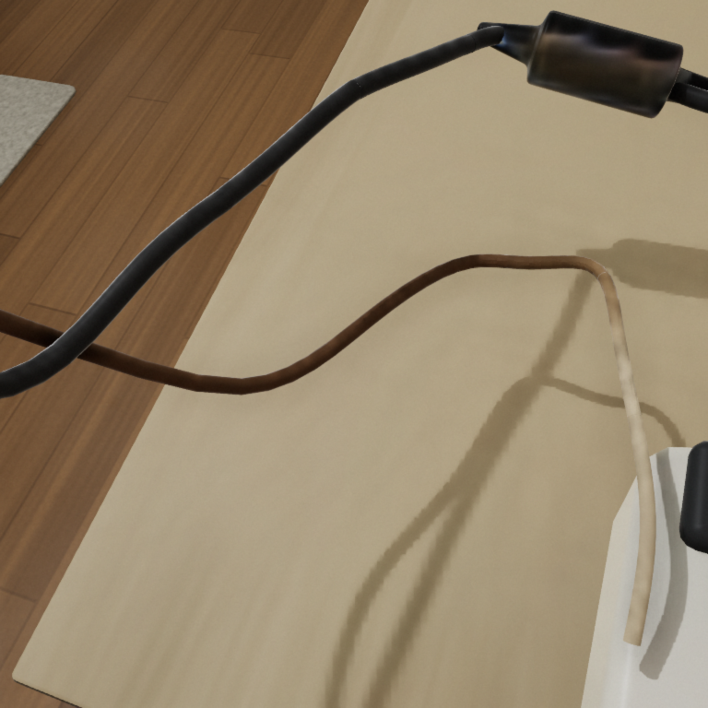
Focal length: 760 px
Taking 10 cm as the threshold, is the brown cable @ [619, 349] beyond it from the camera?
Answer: yes
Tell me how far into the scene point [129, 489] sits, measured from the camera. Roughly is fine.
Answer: 17 cm
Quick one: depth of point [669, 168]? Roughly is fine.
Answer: 21 cm
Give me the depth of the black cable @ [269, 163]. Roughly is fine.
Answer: 13 cm
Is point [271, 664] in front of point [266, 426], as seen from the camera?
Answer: yes
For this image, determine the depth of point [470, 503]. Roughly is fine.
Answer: 16 cm
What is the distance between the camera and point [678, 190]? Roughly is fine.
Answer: 21 cm
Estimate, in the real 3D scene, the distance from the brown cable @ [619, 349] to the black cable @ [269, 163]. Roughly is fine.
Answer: 7 cm
